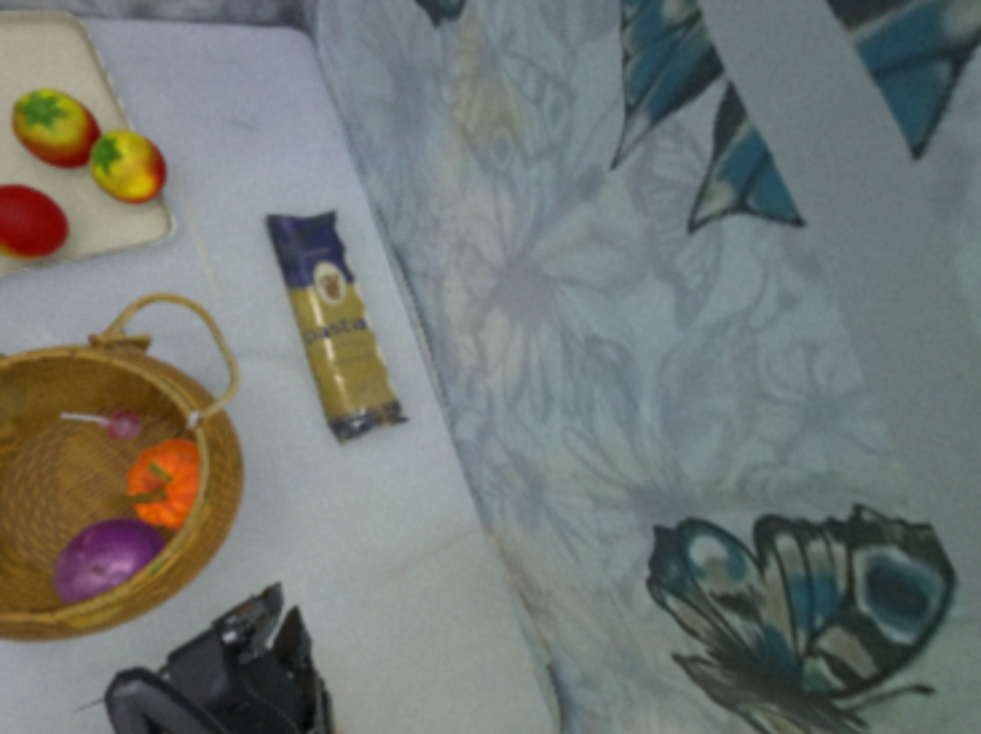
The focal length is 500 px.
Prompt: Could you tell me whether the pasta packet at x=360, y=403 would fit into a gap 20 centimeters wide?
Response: yes

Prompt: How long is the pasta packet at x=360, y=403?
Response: 28.1 centimeters or so.

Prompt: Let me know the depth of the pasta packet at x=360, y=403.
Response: It's 57.8 centimeters away.

